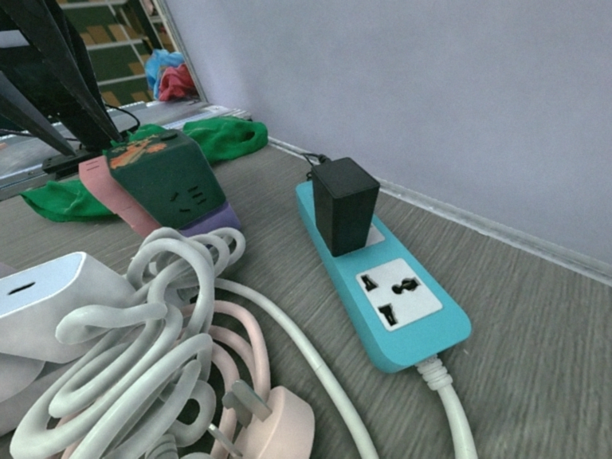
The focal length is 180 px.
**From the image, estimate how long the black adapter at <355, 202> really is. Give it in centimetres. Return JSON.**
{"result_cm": 5.9}

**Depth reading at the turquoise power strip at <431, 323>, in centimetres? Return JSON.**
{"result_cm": 9.1}

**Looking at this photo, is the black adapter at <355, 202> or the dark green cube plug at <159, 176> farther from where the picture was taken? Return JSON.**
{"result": "dark green cube plug"}

